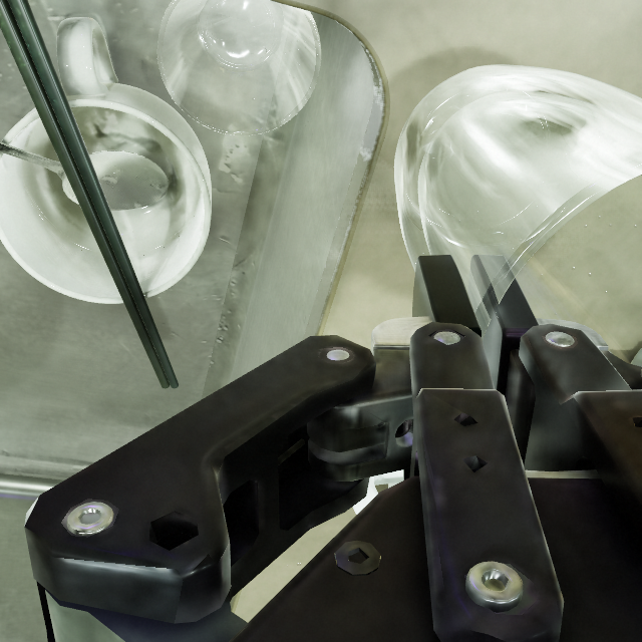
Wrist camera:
| the dark chopsticks near (26, 16)/point (632, 414) closer to camera | Point (632, 414) |
| depth to point (374, 534) | 89 millimeters |
| the chopstick near (6, 20) depth from viewpoint | 330 millimeters |
| point (227, 450) depth from viewpoint | 98 millimeters |
| range to point (498, 580) | 73 millimeters |
| point (546, 40) depth | 263 millimeters |
| point (250, 522) z distance from camera | 110 millimeters |
